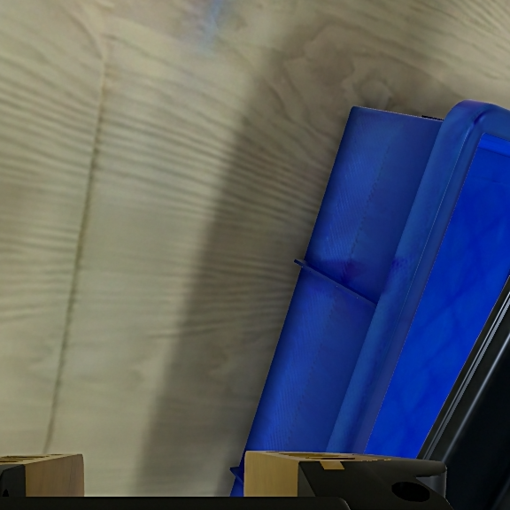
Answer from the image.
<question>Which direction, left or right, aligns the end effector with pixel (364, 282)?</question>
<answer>right</answer>
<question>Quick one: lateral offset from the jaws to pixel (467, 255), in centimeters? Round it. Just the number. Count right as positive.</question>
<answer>+22</answer>
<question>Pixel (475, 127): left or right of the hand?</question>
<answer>right</answer>
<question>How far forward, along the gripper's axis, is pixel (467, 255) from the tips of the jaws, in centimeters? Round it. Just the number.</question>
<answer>32</answer>
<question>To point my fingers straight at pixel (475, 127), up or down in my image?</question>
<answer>up</answer>
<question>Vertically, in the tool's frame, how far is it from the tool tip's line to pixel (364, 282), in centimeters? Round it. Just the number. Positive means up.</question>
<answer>+2</answer>
